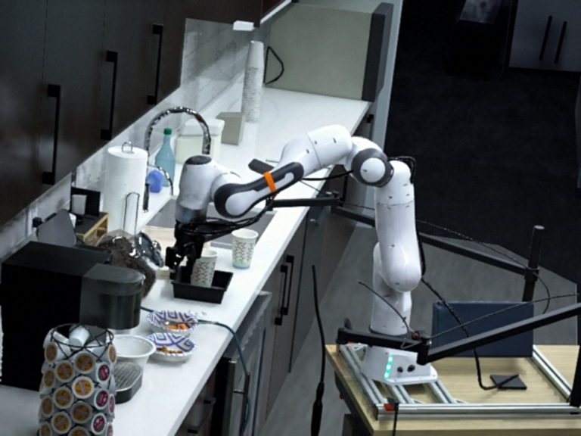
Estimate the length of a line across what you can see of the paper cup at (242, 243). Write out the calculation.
Physical span ≈ 13.5 cm
Edge pixels: (236, 268), (246, 229)
Apparent span = sqrt((246 - 236)^2 + (268 - 229)^2) = 40 px
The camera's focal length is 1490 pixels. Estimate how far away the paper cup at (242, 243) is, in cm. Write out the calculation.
Distance = focal length * physical span / apparent span = 1490 * 13.5 / 40 = 502.9 cm
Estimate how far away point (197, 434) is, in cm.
410.7
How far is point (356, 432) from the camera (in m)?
4.331
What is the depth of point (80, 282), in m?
3.671
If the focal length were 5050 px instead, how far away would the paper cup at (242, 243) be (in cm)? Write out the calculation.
Distance = focal length * physical span / apparent span = 5050 * 13.5 / 40 = 1704.4 cm
